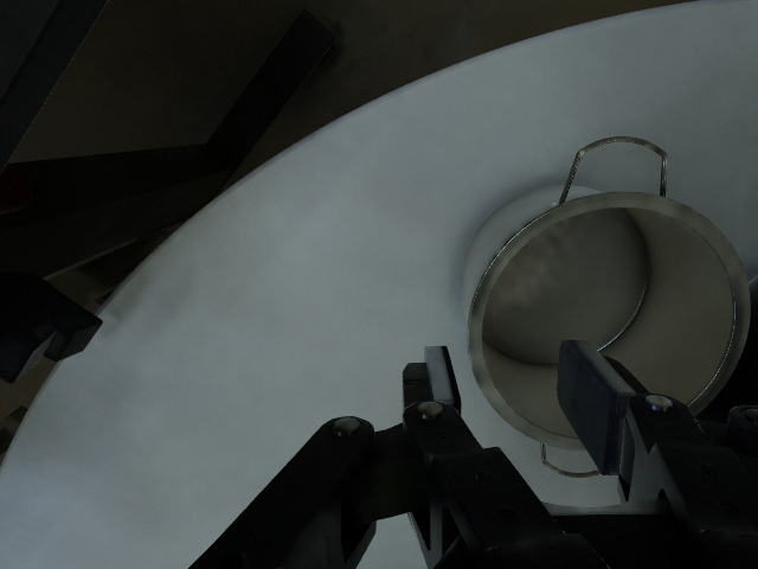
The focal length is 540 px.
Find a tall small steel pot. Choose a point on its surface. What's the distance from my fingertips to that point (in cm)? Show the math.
Where the fingertips would meet: pixel (500, 371), depth ~ 16.4 cm
Tall small steel pot: pixel (525, 261), depth ~ 25.3 cm
Forward = object depth - fingertip depth = 25.3 - 16.4 = 8.9 cm
Right of the fingertips ~ 3.1 cm
Down from the fingertips ~ -3.7 cm
Distance = sqrt(forward**2 + right**2 + down**2) = sqrt(8.9**2 + 3.1**2 + (-3.7)**2) = 10.1 cm
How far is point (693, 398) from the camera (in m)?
0.200
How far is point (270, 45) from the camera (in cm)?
90.6
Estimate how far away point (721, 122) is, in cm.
23.5
